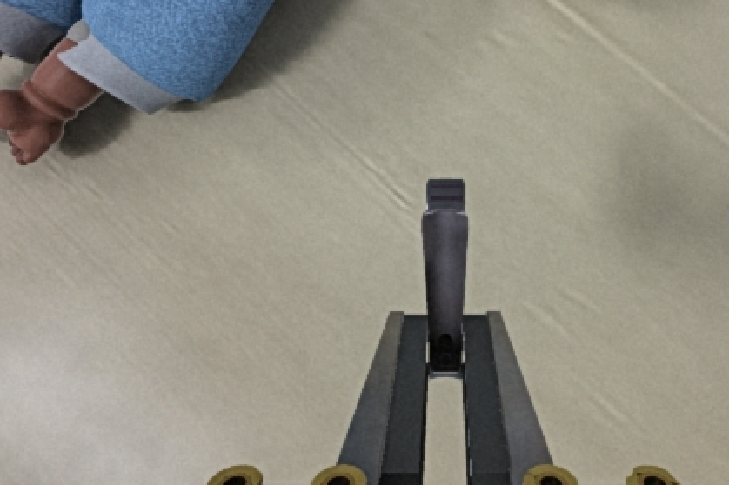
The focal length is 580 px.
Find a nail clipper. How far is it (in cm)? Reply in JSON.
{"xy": [437, 228], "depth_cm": 16.5}
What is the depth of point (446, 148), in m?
0.33
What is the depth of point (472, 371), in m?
0.15
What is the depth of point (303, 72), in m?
0.34
